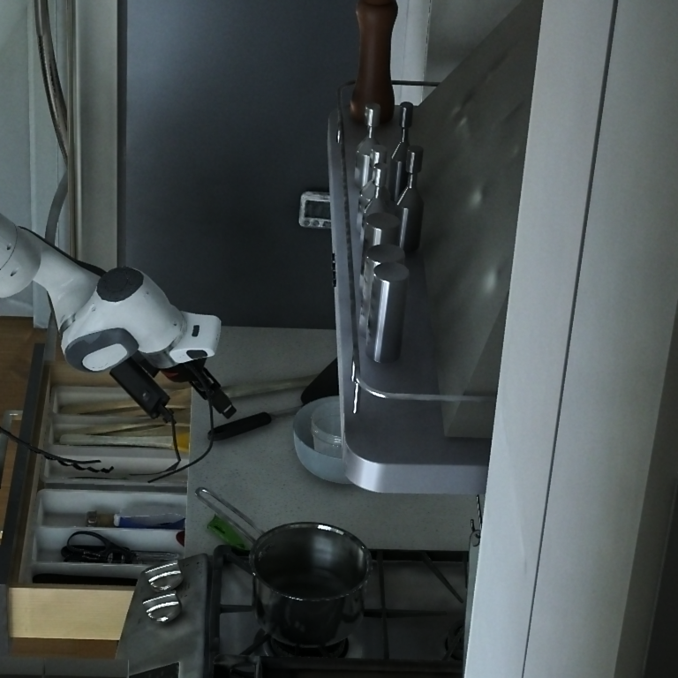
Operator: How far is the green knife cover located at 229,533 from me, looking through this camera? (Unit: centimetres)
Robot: The depth is 337 cm.
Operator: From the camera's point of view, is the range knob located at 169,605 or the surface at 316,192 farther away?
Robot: the surface at 316,192
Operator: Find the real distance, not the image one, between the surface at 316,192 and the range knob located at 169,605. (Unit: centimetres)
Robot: It comes to 84 cm.
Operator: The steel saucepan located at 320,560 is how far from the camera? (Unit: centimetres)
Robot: The steel saucepan located at 320,560 sits about 320 cm away.
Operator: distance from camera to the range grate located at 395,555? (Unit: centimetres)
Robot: 330 cm.
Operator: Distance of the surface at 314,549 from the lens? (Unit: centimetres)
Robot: Approximately 320 cm.
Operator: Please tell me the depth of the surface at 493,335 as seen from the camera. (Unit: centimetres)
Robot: Roughly 225 cm.
